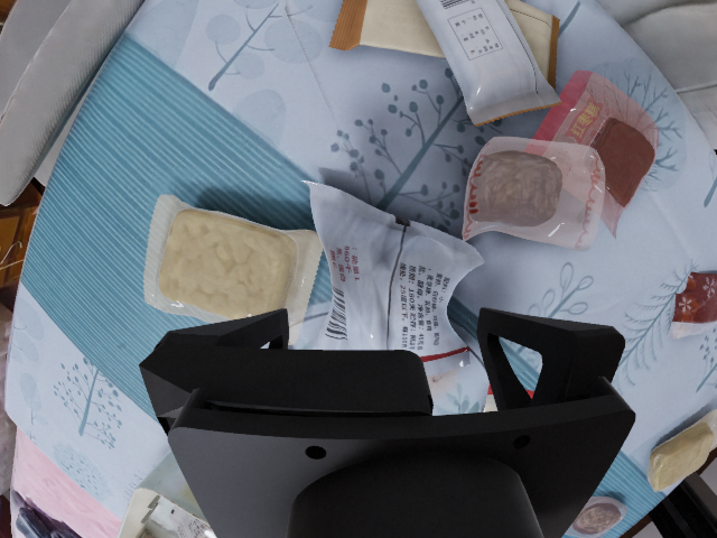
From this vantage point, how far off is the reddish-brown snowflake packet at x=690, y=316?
207 mm.
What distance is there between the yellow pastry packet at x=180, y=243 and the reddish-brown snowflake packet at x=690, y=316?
367 mm.
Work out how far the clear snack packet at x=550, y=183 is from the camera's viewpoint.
182 mm.
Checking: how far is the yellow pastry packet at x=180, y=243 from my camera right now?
195 mm.
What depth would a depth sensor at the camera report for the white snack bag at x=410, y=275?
169 mm.
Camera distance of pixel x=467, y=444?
62 mm.
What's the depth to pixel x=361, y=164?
206 mm.
